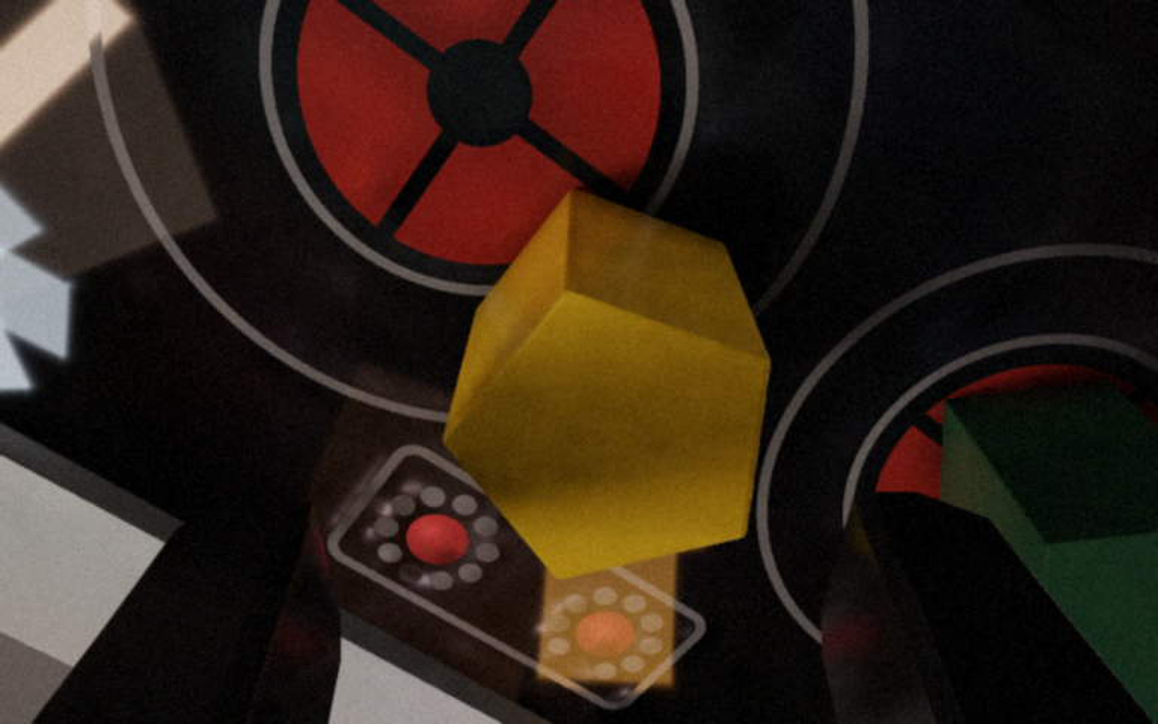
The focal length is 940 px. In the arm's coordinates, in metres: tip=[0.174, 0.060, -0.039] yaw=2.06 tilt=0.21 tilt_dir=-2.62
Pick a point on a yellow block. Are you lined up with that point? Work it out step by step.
Yellow block: pixel (621, 417)
Where the gripper would land: (587, 477)
Error right in the image ≈ 0.004 m
Error up in the image ≈ 0.009 m
Image right, in the arm's axes = (cos(yaw), sin(yaw)) = (cos(2.06), sin(2.06)) = (-0.470, 0.883)
Image up, in the arm's axes = (-sin(yaw), cos(yaw)) = (-0.883, -0.470)
Move = error right · image right + error up · image up = 0.004 · (-0.470, 0.883) + 0.009 · (-0.883, -0.470) = (-0.010, -0.001) m
New position = tip + move = (0.174, 0.060) + (-0.010, -0.001) = (0.164, 0.059) m
Distance to move = √((-0.010)² + (-0.001)²) = 0.010 m
Lined up (within 0.02 m)? 0.010 < 0.02, so yes
